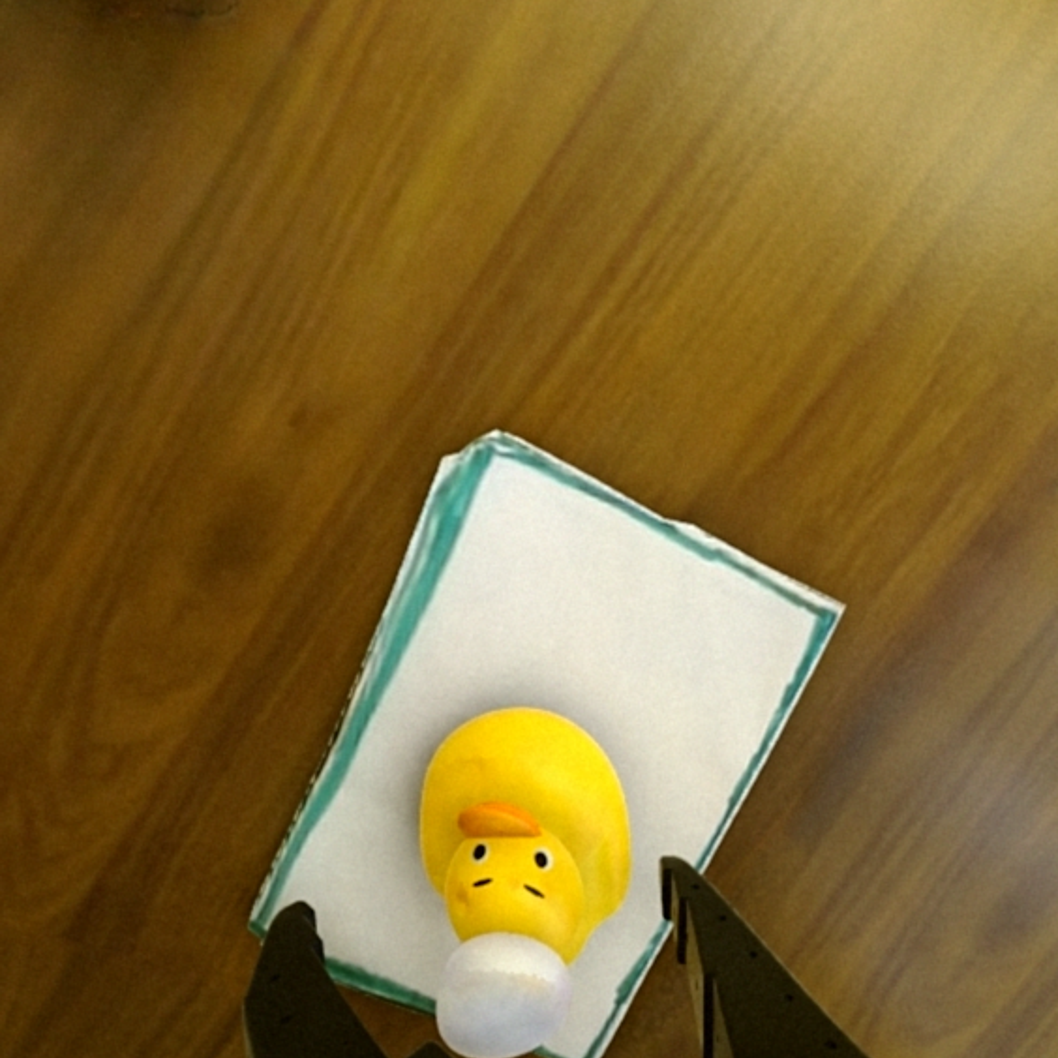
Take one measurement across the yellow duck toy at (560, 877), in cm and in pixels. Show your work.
True size ≈ 4.5 cm
Edges: (435, 890), (629, 871)
Size in pixels = √((629 - 435)² + (890 - 871)²) = 195 px
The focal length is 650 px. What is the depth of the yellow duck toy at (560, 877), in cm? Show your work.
Depth = focal length · true size / size in pixels = 650 · 4.5 / 195 = 15.0 cm
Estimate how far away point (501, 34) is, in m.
0.148
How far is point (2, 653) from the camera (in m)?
0.164
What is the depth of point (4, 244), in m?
0.151
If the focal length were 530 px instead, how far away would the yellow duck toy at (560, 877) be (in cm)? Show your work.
Depth = focal length · true size / size in pixels = 530 · 4.5 / 195 = 12.2 cm
